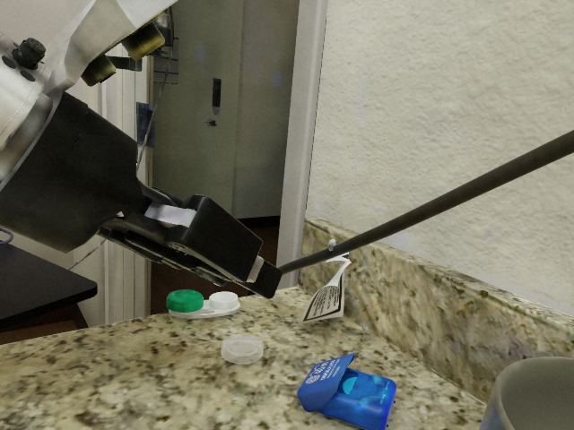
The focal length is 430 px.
Straight-line distance, the white printed paper at 326,305 to the spot at pixel 132,290: 121.2cm.
Relative to the camera, the spot at pixel 132,290 sits at a depth of 144.4cm.
Measured in 3D, the distance from the blue floss container at 341,399 to the spot at pixel 204,249 is 13.0cm.
The depth of the blue floss container at 341,399 is 26.5cm.
From the spot at pixel 100,166 to the spot at pixel 252,389 it is 17.6cm.
The photo places the spot at pixel 100,166 at a depth of 21.2cm.
Compared with the spot at pixel 252,389, the white printed paper at 326,305 is farther from the lens by 8.6cm.
Measured from the camera, the spot at pixel 508,12 is 28.5cm away.
